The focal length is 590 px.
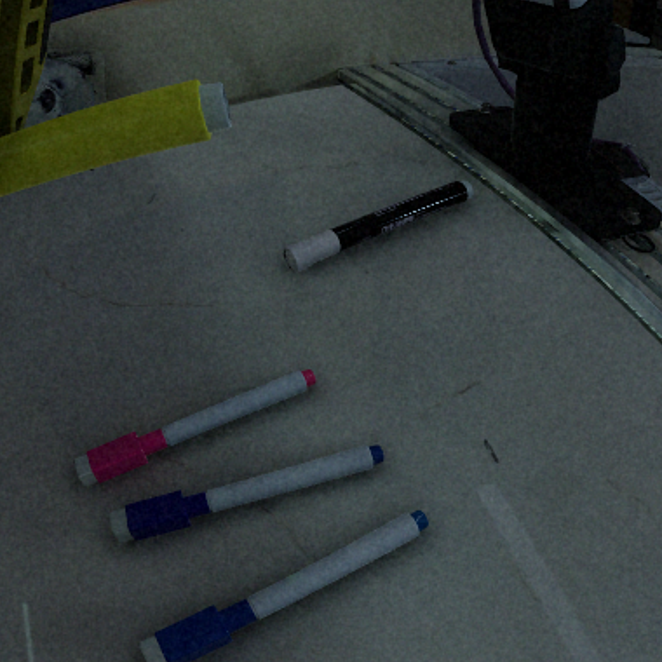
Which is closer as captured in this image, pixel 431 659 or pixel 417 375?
pixel 431 659

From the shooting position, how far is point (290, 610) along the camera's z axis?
0.193 m

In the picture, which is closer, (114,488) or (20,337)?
(114,488)

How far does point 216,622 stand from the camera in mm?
179

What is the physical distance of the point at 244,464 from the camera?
9.57 inches

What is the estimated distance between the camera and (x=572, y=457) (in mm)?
239

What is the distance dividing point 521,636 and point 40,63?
0.796 feet

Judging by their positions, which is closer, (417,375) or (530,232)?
(417,375)

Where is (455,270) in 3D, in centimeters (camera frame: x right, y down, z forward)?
(7.3, -3.6, 34.0)

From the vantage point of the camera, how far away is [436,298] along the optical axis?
1.053 feet

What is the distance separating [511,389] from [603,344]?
0.068m

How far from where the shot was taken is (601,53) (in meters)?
0.324

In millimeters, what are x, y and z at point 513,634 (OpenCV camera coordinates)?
(67, 105, 182)

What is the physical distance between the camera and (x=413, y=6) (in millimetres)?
632

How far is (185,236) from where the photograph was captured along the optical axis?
1.255 feet

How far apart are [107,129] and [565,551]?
0.211m

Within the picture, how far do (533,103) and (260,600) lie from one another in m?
0.366
